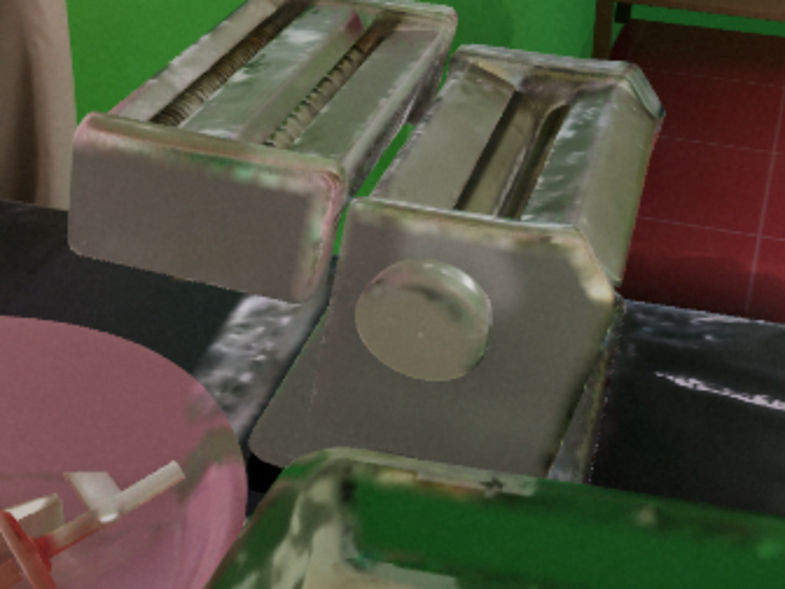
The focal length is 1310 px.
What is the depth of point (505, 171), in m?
0.500
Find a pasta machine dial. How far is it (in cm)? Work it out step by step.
Position in the image: (410, 302)
Endpoints: (355, 320), (492, 320)
Span in the image = 492 - 355 = 137 px
Real span ≈ 4.3 cm
Distance = focal length * real span / span in the image = 1310 * 4.3 / 137 = 41.1 cm
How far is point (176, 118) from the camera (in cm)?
46.8
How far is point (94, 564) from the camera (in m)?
0.439
